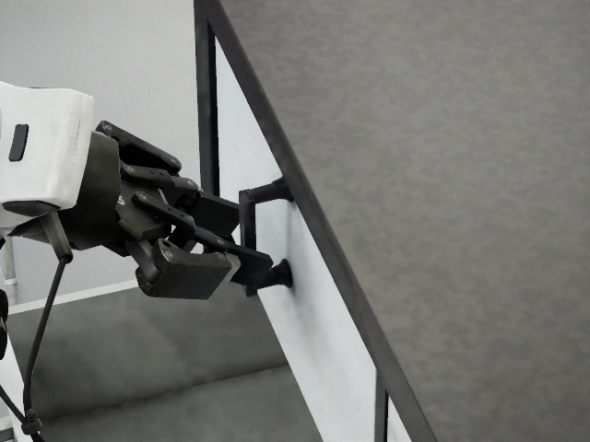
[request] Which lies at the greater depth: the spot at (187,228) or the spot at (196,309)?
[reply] the spot at (196,309)
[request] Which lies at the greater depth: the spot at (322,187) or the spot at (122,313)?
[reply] the spot at (122,313)
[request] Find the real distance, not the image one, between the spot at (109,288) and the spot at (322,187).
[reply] 1.1 ft
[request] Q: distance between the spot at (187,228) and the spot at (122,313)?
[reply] 0.9 ft
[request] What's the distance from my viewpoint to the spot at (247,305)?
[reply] 5.5 ft
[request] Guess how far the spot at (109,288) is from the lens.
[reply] 5.3 ft
